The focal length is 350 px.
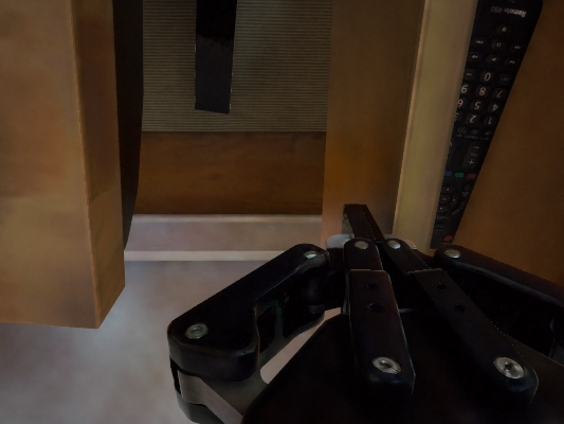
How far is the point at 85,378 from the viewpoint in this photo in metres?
0.504

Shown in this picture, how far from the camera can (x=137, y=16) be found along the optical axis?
0.170 metres

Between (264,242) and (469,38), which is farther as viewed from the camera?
(264,242)

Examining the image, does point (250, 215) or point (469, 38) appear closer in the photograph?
point (469, 38)

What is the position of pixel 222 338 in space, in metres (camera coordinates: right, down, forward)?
(-0.014, 0.030, 0.083)

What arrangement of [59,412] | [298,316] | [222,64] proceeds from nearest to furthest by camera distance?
[298,316]
[59,412]
[222,64]

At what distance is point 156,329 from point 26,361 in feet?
0.596

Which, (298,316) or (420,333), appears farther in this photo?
(298,316)

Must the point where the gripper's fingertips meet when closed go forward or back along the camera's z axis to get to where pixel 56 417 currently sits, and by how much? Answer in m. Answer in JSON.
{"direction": "forward", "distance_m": 0.281}

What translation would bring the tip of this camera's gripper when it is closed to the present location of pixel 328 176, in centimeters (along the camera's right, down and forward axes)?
(0.9, -3.8, 15.4)

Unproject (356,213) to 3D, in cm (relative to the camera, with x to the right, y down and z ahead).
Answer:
(3.3, 0.1, 15.5)

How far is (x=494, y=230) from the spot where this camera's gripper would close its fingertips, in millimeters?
256

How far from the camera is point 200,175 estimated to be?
89.1cm

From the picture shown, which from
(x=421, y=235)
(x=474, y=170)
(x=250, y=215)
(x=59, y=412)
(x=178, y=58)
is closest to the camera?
(x=421, y=235)

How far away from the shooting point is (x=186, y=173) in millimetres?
888

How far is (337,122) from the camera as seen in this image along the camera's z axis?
0.916ft

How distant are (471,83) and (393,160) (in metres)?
0.169

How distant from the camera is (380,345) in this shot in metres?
0.076

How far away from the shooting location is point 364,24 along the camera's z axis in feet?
0.635

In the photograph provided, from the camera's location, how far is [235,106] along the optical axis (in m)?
0.820

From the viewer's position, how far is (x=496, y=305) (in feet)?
0.378

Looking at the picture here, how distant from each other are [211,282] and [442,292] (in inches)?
25.97

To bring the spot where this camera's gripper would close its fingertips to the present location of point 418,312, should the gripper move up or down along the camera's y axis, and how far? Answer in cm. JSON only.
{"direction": "down", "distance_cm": 2.2}

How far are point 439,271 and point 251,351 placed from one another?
0.193ft

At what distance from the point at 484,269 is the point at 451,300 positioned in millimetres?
29

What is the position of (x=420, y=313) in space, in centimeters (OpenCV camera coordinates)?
(3.8, 2.8, 9.6)

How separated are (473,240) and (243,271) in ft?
1.611
